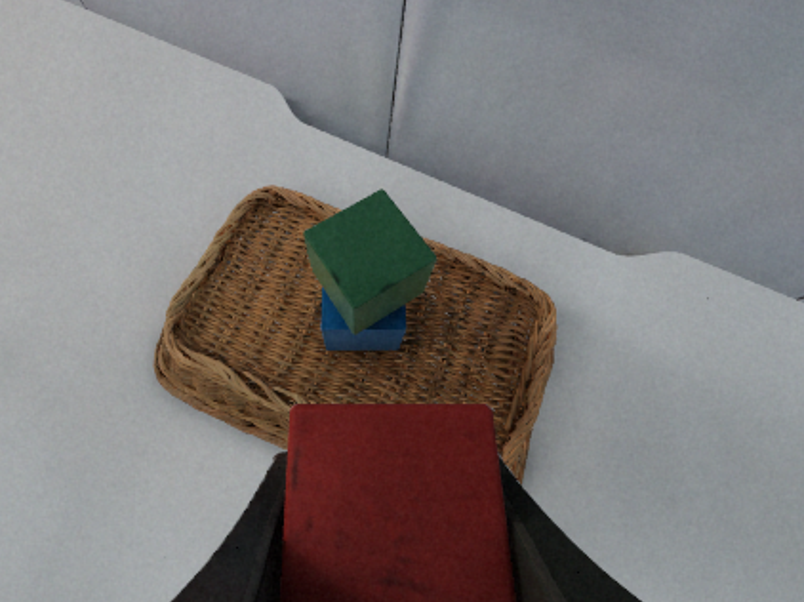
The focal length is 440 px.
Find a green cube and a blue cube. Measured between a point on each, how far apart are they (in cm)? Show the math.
Green cube: pixel (370, 277), depth ≈ 21.5 cm
Blue cube: pixel (330, 326), depth ≈ 25.6 cm
Gap across the image ≈ 3.7 cm
Depth gap = 25.6 − 21.5 = 4.1 cm
Distance = √(gap across the image² + depth gap²) = √(3.7² + 4.1²) = 5.5 cm
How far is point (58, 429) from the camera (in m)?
0.34
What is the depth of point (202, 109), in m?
0.47
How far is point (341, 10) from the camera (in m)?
0.36
